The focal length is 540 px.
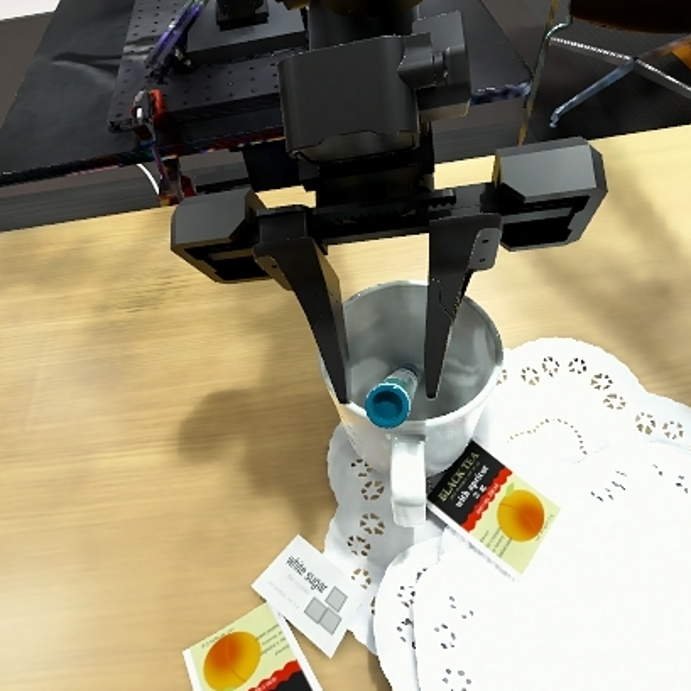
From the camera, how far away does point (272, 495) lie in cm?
33.4

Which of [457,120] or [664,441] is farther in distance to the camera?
[457,120]

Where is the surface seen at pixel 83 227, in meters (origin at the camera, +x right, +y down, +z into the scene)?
(-0.253, -0.114, 0.508)

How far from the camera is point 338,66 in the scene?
0.181 metres

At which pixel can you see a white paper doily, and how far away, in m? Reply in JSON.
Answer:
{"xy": [517, 401], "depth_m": 0.358}

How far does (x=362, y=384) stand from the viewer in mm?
358

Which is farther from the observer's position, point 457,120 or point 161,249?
point 457,120

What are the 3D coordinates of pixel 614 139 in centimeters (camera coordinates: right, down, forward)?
(24.9, -19.2, 51.4)

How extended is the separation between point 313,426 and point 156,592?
0.135m

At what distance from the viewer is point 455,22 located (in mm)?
187

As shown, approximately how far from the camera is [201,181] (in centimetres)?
162.8

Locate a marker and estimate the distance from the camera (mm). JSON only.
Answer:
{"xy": [380, 406], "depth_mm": 239}

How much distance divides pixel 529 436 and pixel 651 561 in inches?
3.50

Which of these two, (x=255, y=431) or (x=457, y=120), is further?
(x=457, y=120)

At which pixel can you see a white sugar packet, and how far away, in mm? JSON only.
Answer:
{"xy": [299, 593], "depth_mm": 295}

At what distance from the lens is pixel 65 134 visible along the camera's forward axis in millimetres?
599

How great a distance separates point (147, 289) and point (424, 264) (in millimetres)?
233

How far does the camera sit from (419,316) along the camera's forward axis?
32.8cm

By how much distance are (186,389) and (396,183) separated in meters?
0.222

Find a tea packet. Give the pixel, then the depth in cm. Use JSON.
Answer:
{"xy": [249, 654], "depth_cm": 28.1}

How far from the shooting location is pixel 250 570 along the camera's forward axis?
1.013 ft
